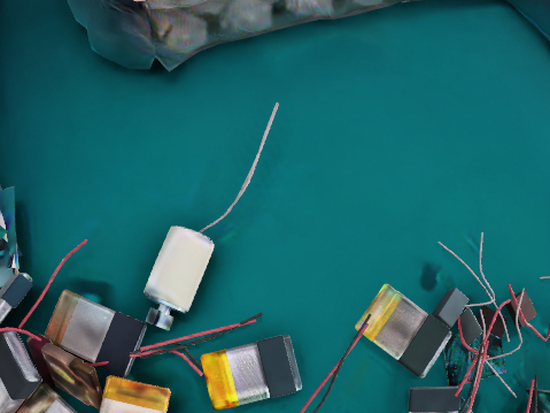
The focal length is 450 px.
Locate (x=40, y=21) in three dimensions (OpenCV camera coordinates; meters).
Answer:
(-0.110, -0.092, 0.185)

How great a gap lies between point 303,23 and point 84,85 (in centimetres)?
10.1

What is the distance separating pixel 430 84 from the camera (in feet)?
0.635

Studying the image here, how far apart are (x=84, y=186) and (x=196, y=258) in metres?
0.057

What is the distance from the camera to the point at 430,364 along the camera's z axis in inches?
5.80

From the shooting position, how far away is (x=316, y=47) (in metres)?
0.193

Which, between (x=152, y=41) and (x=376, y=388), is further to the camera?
(x=152, y=41)

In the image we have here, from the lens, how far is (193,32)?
7.02 inches

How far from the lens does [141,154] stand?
0.167 meters

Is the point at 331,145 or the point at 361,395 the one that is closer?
the point at 361,395

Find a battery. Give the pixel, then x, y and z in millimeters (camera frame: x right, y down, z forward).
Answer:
(114,330), at (-53, 40, 137)

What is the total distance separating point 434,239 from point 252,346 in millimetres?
81

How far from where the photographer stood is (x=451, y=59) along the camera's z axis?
0.201 m

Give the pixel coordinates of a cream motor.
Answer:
(181, 253)

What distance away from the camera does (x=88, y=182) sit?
0.528 ft

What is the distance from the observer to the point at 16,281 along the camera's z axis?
12.9 centimetres

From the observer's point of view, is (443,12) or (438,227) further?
(443,12)

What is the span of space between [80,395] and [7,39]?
0.165 m

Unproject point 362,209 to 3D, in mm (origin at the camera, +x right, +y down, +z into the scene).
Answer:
(33, 1, 169)
